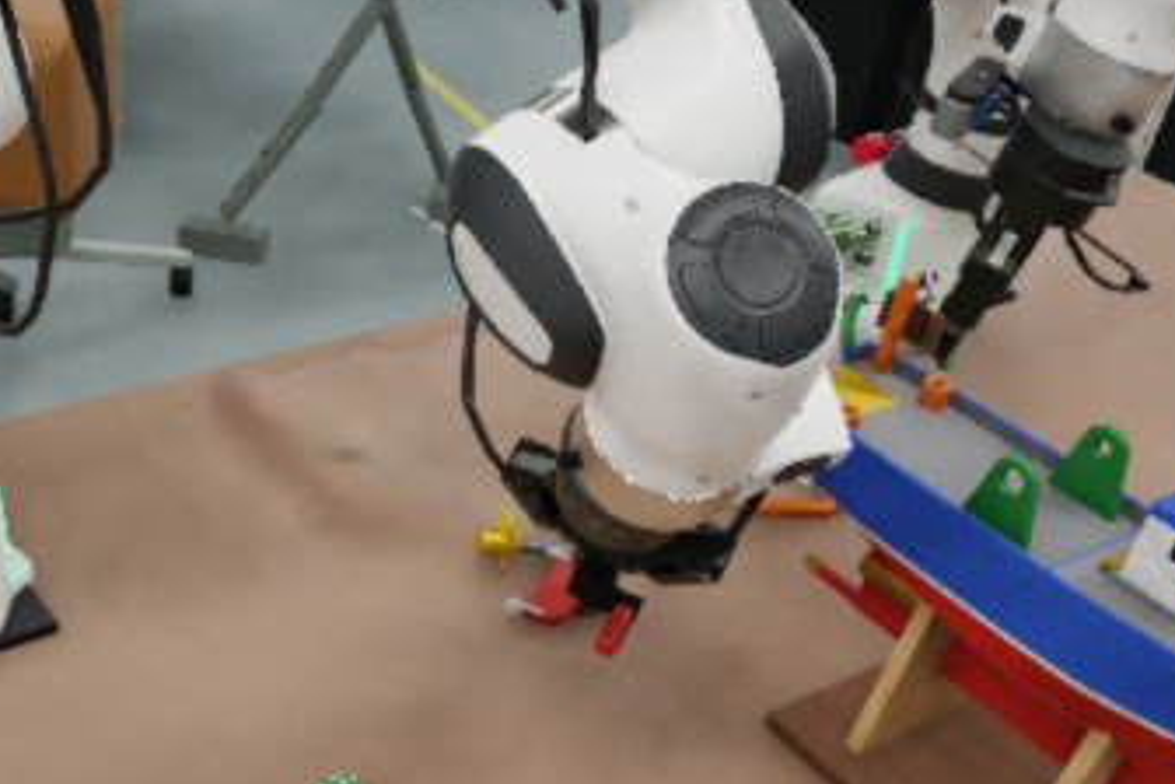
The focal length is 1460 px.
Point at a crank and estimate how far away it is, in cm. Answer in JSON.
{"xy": [613, 635], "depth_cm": 84.0}
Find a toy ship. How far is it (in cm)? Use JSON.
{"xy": [1033, 761], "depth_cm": 95.3}
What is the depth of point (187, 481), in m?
1.11
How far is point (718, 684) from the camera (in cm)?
100.0
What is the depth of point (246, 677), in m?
0.95
